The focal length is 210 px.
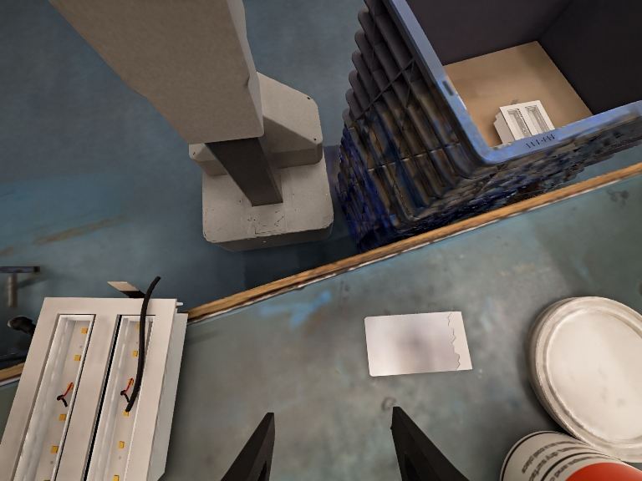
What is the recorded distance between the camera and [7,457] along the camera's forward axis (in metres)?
0.145

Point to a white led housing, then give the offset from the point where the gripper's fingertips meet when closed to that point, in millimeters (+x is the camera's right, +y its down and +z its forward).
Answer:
(95, 343), offset (-177, -4, 64)

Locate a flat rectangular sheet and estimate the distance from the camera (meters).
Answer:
(419, 331), 0.201 meters

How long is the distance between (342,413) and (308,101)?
2.967ft

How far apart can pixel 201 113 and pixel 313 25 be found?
1.534 m

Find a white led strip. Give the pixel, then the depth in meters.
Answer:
[118, 446], 0.154 meters

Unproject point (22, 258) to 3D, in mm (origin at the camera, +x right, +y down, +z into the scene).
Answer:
(-1416, 85, 1011)

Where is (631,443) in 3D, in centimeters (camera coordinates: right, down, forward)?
(25.4, 16.6, 17.5)

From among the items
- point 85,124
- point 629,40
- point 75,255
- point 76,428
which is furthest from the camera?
point 85,124

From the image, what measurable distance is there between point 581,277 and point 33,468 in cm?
48.7

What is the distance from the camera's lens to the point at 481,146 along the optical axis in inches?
10.64

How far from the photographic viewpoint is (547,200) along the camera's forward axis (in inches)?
9.24

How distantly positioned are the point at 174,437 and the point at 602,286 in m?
0.425

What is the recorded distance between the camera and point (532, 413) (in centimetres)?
18.8

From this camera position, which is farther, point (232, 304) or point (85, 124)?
point (85, 124)

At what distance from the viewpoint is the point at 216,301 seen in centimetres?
20.7

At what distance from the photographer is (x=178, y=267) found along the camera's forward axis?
1008mm

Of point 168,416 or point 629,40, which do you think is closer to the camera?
point 168,416

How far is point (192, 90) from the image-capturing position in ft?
1.115

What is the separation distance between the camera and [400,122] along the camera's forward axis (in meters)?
0.404
